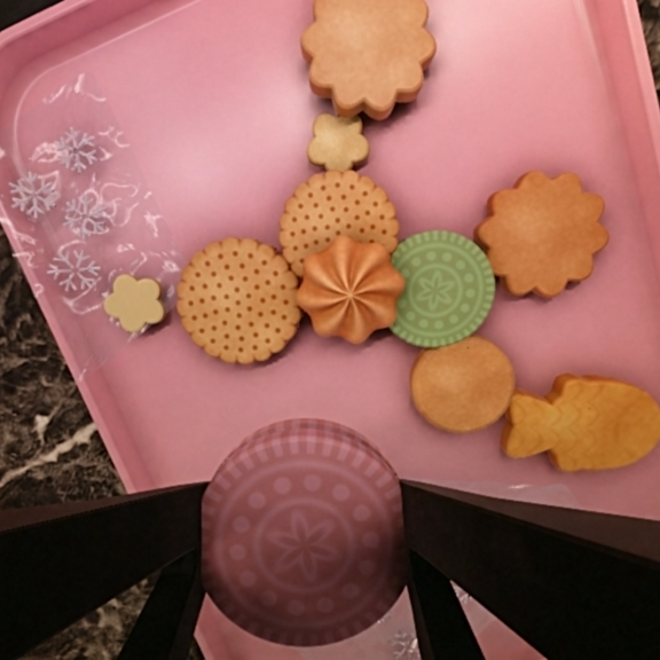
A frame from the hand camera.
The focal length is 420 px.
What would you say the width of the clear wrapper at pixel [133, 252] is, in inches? approximately 2.1 inches
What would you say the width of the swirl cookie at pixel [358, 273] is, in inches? approximately 1.3 inches
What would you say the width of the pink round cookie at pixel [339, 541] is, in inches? approximately 1.4 inches
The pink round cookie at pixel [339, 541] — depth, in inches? approximately 3.0 inches
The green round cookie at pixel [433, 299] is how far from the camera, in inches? approximately 5.7 inches
